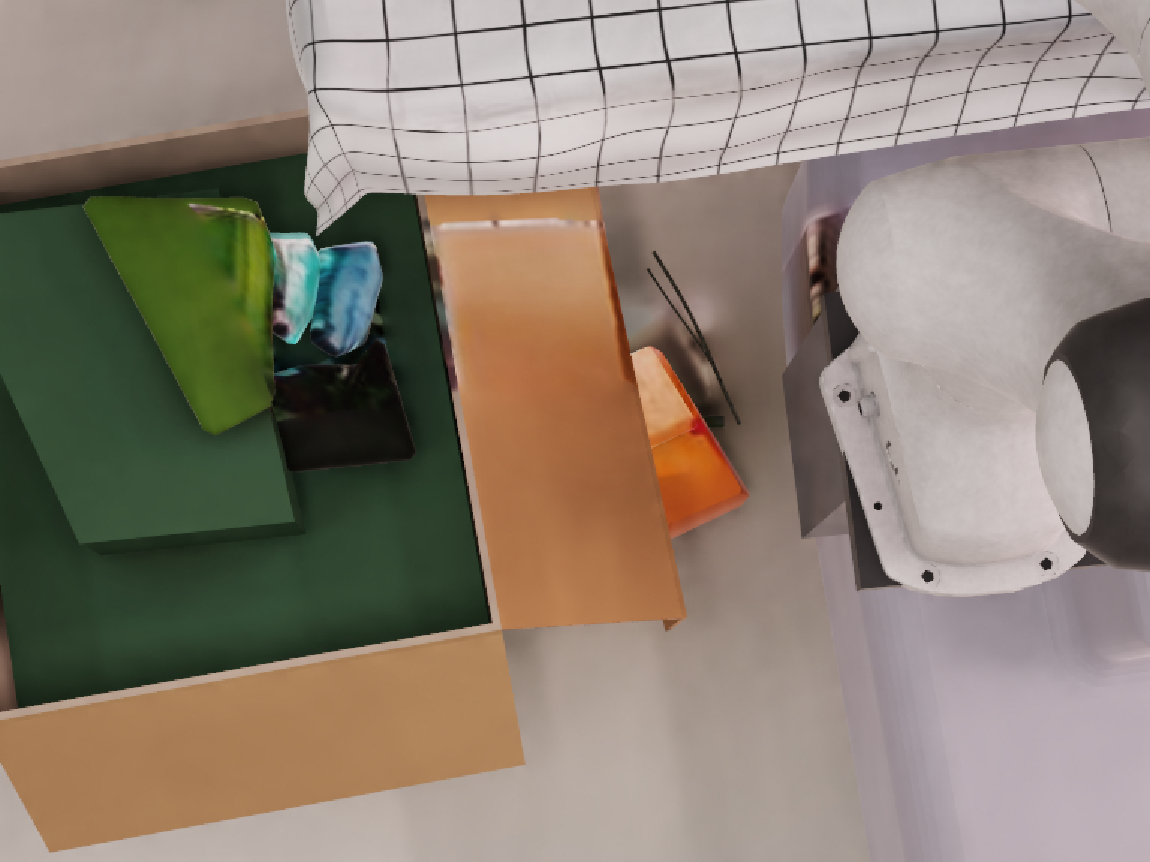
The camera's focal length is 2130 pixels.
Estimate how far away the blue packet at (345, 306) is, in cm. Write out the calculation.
Actual size ≈ 9.0 cm
Edges: (340, 356), (353, 244)
Apparent size = √((353 - 340)² + (356 - 244)²) = 113 px
Depth = focal length × actual size / apparent size = 2130 × 9.0 / 113 = 169.6 cm
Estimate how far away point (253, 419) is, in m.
1.66
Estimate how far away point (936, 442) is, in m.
1.34
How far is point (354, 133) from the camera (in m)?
1.51
